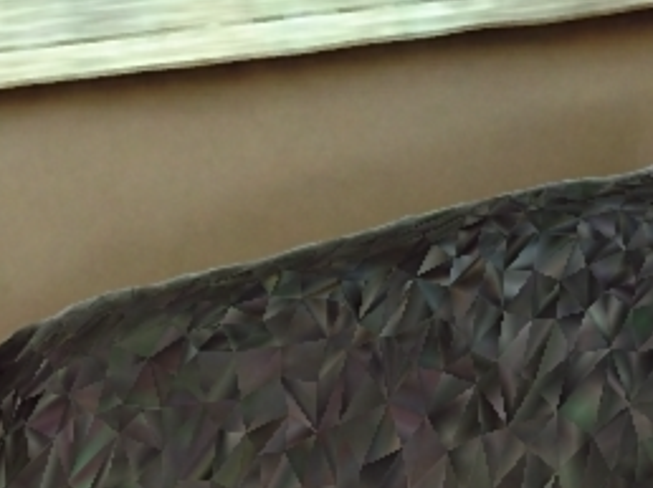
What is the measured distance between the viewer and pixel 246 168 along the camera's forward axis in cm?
78.3

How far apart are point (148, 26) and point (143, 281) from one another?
35 mm

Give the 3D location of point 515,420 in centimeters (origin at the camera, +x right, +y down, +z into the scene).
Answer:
(2.0, 1.9, 68.0)

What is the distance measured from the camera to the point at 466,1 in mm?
788

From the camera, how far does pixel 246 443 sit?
67.9 centimetres

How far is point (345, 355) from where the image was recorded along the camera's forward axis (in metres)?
0.684

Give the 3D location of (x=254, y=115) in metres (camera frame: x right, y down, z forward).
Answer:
(-0.009, -0.016, 0.787)

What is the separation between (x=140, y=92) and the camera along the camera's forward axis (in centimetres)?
78.9

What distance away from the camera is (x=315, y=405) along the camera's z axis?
0.681 meters

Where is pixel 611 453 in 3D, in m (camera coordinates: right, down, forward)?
(0.030, 0.022, 0.679)

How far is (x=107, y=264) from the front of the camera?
2.544 ft

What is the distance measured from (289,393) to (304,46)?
112 millimetres

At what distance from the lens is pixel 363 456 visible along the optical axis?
67.8 cm

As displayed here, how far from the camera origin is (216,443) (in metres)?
0.679
